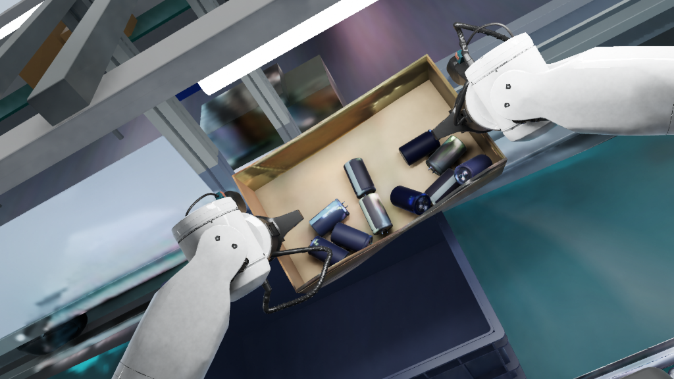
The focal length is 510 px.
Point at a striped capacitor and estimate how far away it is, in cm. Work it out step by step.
Pixel: (331, 214)
Edge pixels: (314, 229), (343, 205)
Apparent span = sqrt((343 - 314)^2 + (229 - 205)^2) = 38 px
Real span ≈ 6.2 cm
Distance from the camera = focal length * real span / apparent span = 510 * 6.2 / 38 = 83.2 cm
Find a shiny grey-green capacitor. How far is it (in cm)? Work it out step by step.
Pixel: (438, 165)
Edge pixels: (431, 170), (460, 140)
Apparent span = sqrt((460 - 431)^2 + (170 - 140)^2) = 42 px
Real span ≈ 6.9 cm
Distance from the camera = focal length * real span / apparent span = 510 * 6.9 / 42 = 83.8 cm
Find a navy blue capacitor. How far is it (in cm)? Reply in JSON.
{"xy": [426, 147], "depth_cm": 83.6}
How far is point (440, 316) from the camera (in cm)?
110.5
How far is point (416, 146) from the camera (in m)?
0.837
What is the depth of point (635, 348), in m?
0.923
